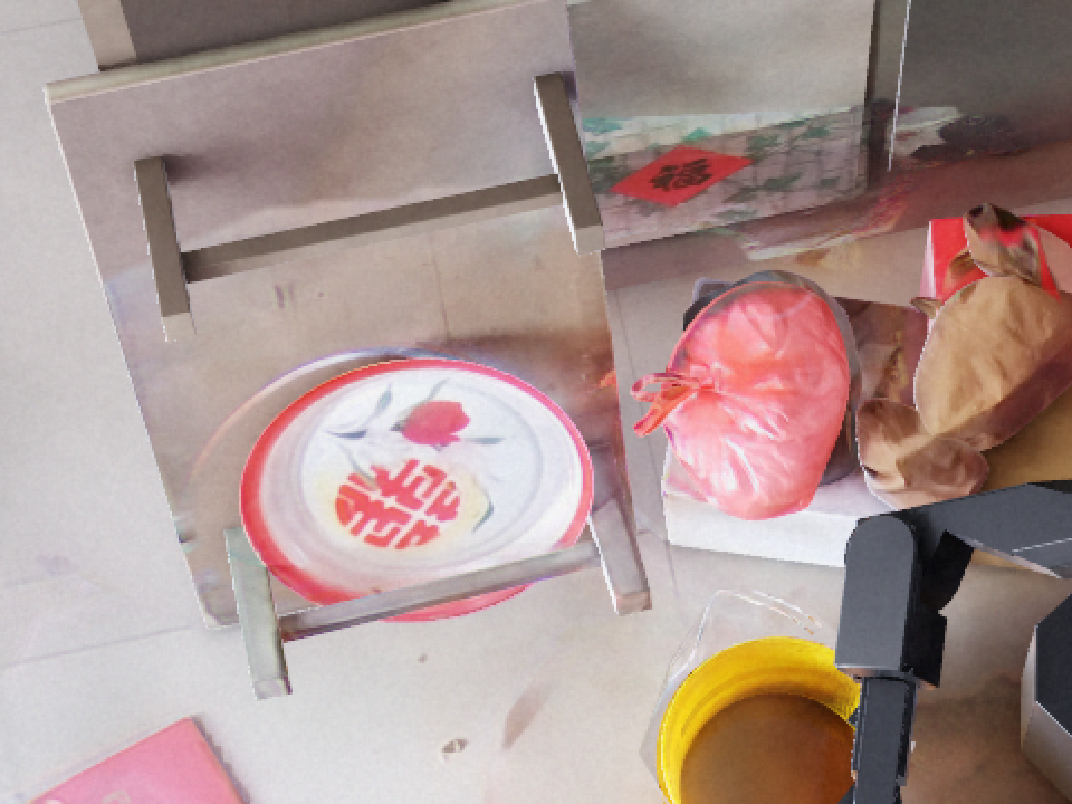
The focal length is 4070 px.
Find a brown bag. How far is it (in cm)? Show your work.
Position in the image: (1010, 333)
Edges: (866, 480), (1040, 288)
Span in pixels = √((1040 - 866)² + (480 - 288)²) = 259 px
Physical span ≈ 29.1 cm
Distance = focal length · physical span / span in pixels = 4070 · 29.1 / 259 = 457.3 cm
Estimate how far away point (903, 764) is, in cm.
421.3
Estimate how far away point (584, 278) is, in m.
4.43
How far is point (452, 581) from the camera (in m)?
4.58
